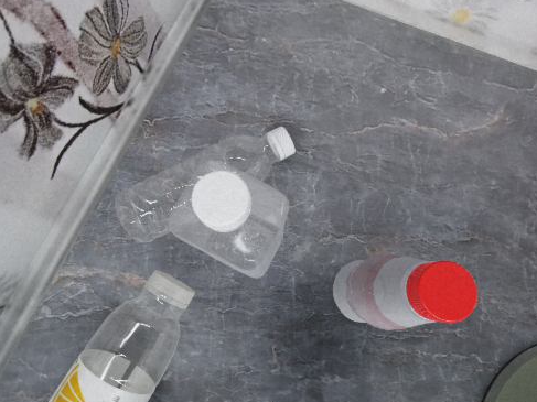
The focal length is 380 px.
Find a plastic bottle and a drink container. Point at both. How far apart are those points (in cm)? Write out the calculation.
Plastic bottle: at (361, 280), depth ≈ 26.9 cm
Drink container: at (104, 379), depth ≈ 28.6 cm
Difference in the image plane ≈ 20.4 cm
Depth difference = 28.6 - 26.9 = 1.7 cm
Total distance = √(difference in the image plane² + depth difference²) = √(20.4² + 1.7²) = 20.5 cm
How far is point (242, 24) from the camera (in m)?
0.448
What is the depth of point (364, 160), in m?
0.412
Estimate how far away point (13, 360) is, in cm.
34.7
